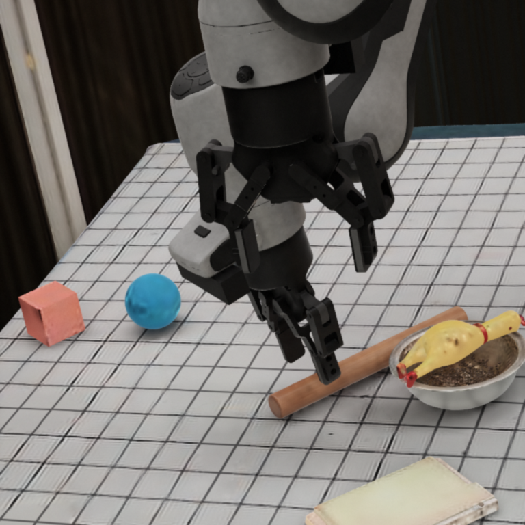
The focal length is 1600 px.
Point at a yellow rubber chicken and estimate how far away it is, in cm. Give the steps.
Location: (440, 338)
Edge pixels: (446, 320), (466, 356)
Size in pixels = √((466 − 446)² + (356 − 320)²) = 41 px
Real size ≈ 4.0 cm
Depth = focal length × real size ÷ size in pixels = 1600 × 4.0 ÷ 41 = 156.1 cm
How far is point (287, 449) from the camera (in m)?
1.548
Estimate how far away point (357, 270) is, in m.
1.202
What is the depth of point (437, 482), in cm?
143.6
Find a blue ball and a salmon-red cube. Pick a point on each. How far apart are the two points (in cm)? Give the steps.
Blue ball: at (154, 303), depth ≈ 177.8 cm
Salmon-red cube: at (48, 313), depth ≈ 180.8 cm
Offset in the image plane ≈ 12.3 cm
Depth offset = 180.8 − 177.8 = 3.0 cm
Total distance = √(offset in the image plane² + depth offset²) = √(12.3² + 3.0²) = 12.7 cm
